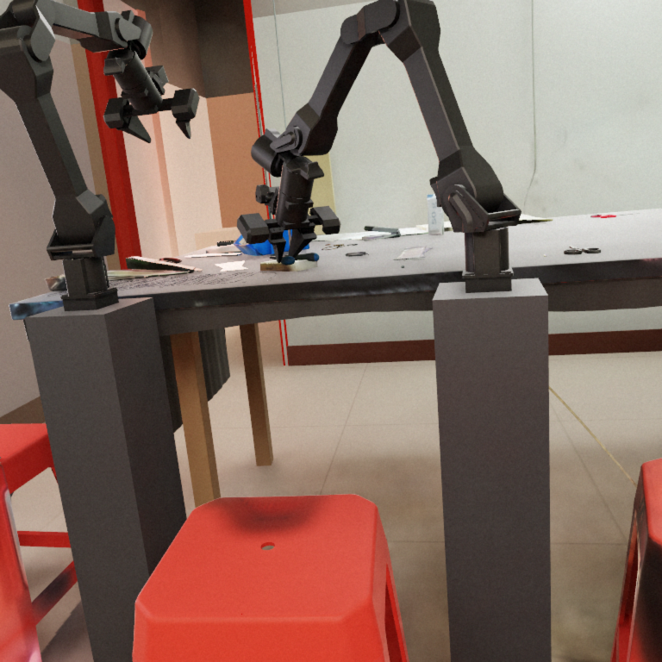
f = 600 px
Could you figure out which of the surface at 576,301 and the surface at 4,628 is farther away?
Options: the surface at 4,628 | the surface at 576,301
the surface at 4,628
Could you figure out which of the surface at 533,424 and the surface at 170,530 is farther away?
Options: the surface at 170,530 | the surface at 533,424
the surface at 170,530
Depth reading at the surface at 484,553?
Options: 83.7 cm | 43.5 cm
83.7 cm
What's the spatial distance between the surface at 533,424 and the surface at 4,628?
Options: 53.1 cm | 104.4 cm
104.4 cm
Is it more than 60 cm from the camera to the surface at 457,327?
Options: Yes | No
Yes
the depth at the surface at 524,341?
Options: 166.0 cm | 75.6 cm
75.6 cm
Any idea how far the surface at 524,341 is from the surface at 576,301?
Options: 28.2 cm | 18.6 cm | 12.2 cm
28.2 cm
